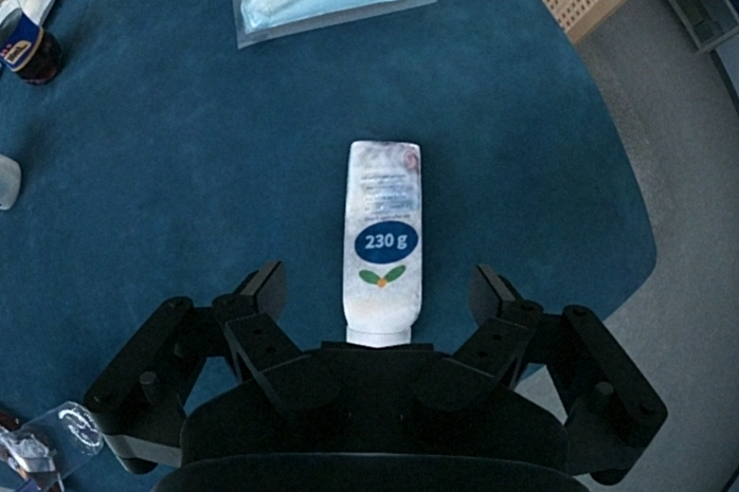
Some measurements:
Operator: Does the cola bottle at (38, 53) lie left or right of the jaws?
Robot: Left
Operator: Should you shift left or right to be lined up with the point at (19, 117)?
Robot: Left
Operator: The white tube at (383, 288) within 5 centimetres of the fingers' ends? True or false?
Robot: True
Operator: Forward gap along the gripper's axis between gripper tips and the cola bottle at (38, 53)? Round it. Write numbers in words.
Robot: Seven centimetres
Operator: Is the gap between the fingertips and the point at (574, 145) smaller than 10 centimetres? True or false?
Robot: False
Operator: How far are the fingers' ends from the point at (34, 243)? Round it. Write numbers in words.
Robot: Thirty-three centimetres
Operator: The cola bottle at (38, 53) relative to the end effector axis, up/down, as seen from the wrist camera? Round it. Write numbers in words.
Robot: Up by eighteen centimetres
